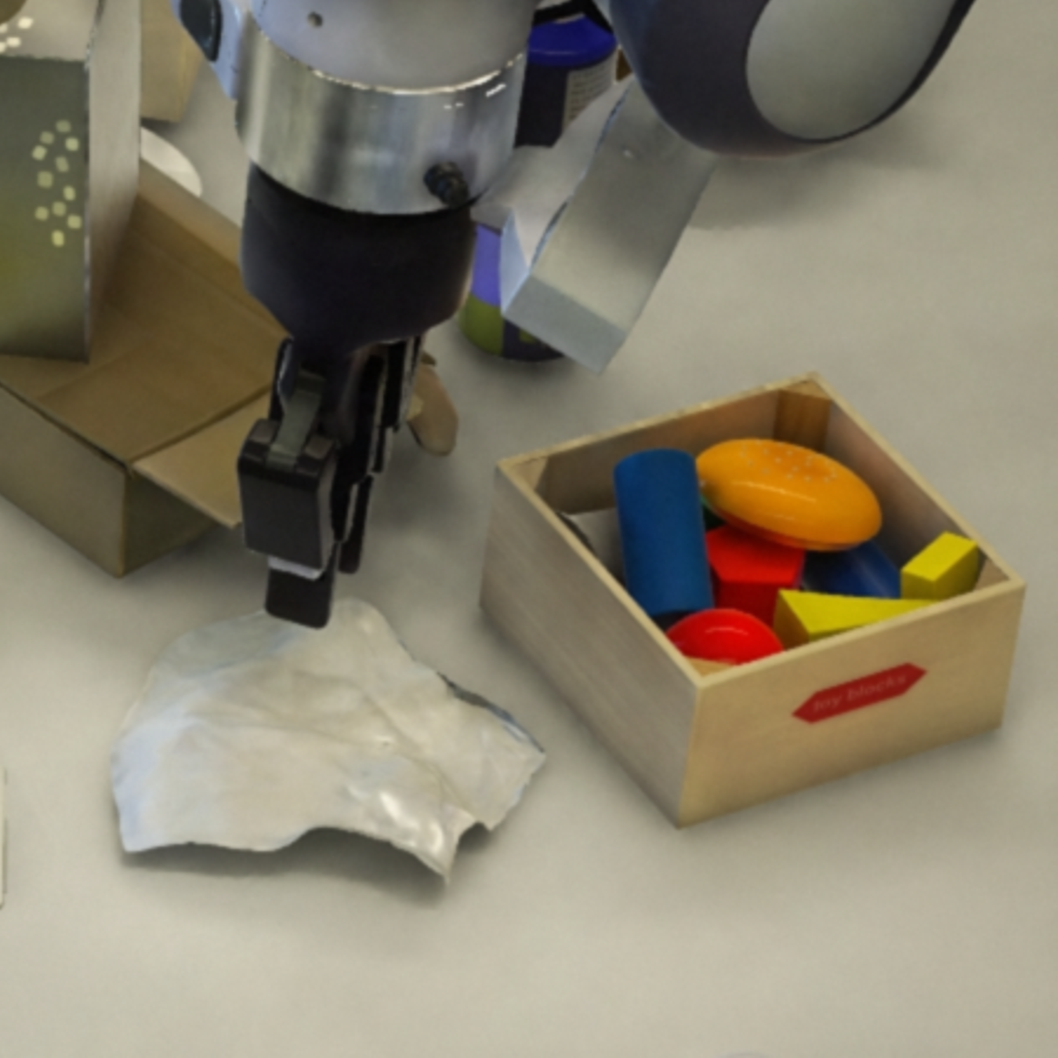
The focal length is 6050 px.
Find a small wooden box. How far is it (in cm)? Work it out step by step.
Position in the image: (612, 647)
Edges: (529, 664), (970, 526)
Span in the image = sqrt((970 - 529)^2 + (664 - 526)^2) = 462 px
True span: about 15.6 cm
Depth = focal length * true span / span in the image = 6050 * 15.6 / 462 = 204.3 cm
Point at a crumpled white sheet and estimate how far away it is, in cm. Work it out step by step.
Position in the image: (375, 744)
Edges: (129, 711), (545, 754)
Span in the image = sqrt((545 - 129)^2 + (754 - 711)^2) = 418 px
True span: about 14.0 cm
Depth = focal length * true span / span in the image = 6050 * 14.0 / 418 = 202.6 cm
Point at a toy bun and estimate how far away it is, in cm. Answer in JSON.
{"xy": [781, 506], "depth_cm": 204.4}
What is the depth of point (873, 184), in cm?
231.4
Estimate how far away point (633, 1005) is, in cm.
193.1
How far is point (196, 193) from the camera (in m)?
2.27
